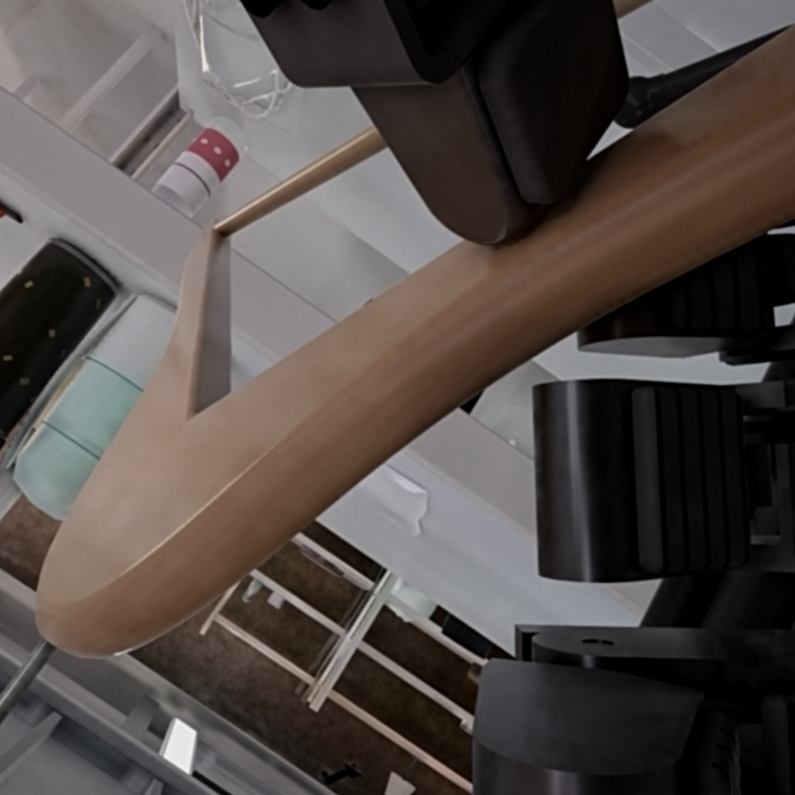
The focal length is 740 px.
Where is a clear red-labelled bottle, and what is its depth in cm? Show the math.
Pixel: (205, 174)
Endpoints: (184, 150), (221, 181)
Span in pixels = √((221 - 184)² + (181 - 150)²) = 48 px
Physical span ≈ 7.0 cm
Distance from the camera = focal length · physical span / span in pixels = 740 · 7.0 / 48 = 107.9 cm
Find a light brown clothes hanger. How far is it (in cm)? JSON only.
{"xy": [655, 204], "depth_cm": 7.1}
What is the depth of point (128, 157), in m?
1.188
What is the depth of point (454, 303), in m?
0.084
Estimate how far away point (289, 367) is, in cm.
11.4
